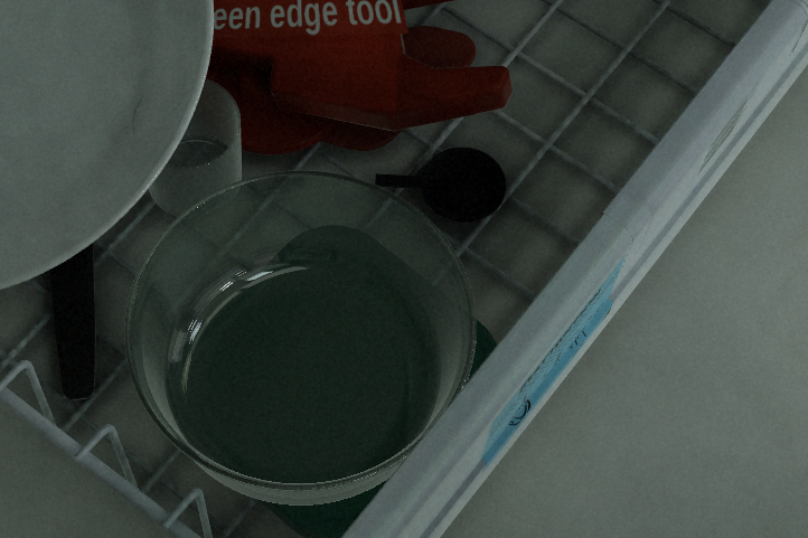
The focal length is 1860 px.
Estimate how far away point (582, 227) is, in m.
0.907
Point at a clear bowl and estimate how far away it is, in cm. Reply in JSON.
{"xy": [234, 336], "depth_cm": 85.3}
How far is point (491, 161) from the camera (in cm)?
90.2
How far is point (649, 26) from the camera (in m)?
0.955
